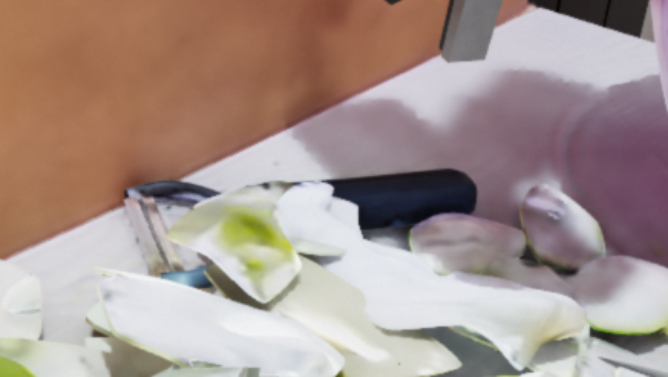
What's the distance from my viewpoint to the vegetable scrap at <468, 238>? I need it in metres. 0.379 m
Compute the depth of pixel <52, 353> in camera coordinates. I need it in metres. 0.279 m
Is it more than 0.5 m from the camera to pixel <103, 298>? no
